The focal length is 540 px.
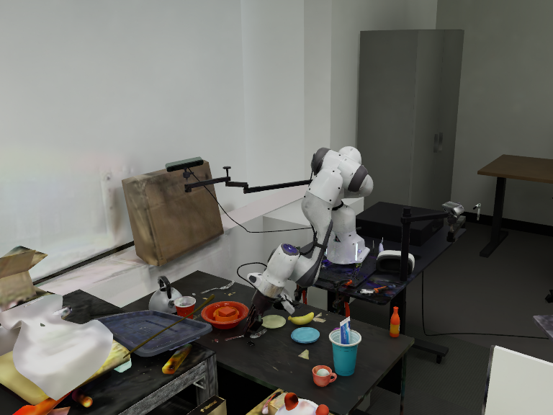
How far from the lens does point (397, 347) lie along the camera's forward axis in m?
1.843

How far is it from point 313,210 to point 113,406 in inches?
34.75

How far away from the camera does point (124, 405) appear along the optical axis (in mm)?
1453

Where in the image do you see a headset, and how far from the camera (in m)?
(383, 265), 2.386 m

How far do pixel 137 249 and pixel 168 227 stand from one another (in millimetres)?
208

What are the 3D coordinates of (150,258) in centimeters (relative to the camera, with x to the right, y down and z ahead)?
(-60.4, 24.3, 258.8)

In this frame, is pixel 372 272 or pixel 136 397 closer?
pixel 136 397

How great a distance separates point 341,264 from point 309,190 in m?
0.572

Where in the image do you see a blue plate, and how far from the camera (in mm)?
(312, 335), 1911 mm

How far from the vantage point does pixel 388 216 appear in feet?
9.362

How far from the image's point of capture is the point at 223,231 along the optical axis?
298.9 cm

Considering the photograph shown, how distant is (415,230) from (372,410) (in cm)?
90.9

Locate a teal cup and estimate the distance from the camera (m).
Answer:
(349,353), 1.660 m

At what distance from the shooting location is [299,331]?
193.6 centimetres

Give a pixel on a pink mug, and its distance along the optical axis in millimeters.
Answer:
[320, 380], 1628 millimeters

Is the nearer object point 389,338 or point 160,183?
point 389,338

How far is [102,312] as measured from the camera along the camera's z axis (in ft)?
6.452

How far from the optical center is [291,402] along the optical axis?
1.209m

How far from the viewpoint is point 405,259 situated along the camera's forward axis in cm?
227.1

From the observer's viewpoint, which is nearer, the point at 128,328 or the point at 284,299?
the point at 128,328

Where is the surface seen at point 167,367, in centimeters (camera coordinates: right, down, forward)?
(-31.9, 46.8, 158.3)
